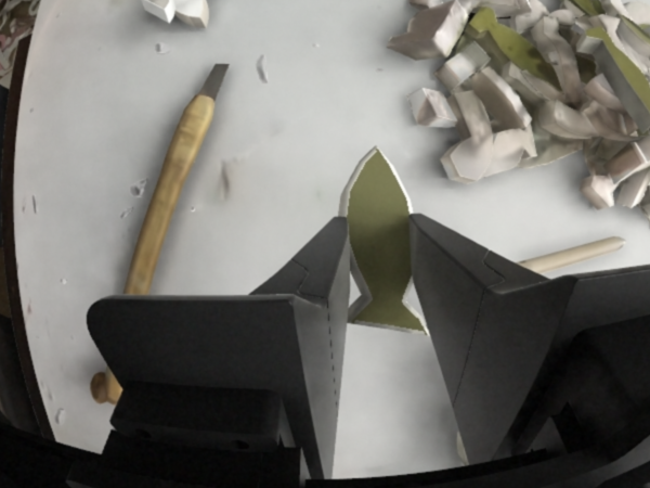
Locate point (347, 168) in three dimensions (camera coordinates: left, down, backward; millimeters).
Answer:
(-11, -37, -178)

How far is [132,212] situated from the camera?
18.1 centimetres

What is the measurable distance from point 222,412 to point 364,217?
0.246 feet

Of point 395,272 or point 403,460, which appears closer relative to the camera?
point 395,272

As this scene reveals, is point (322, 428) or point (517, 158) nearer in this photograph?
point (322, 428)

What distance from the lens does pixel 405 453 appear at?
17.3 cm

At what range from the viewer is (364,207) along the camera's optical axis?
0.351ft

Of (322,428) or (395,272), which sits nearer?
(322,428)

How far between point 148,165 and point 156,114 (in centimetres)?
2.9

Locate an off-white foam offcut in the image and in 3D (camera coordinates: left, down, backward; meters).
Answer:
(437,37), at (-0.054, -0.101, -0.155)

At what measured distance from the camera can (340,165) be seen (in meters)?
0.179

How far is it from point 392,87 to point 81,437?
280 mm

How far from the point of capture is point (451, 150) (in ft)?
0.549

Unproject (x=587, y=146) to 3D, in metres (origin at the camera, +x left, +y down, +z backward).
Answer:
(-0.153, -0.056, -0.173)

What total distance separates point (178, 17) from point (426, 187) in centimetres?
17.9

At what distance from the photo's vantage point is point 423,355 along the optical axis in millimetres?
175

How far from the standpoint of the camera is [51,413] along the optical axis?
7.06 inches

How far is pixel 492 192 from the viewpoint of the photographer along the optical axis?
0.578 ft
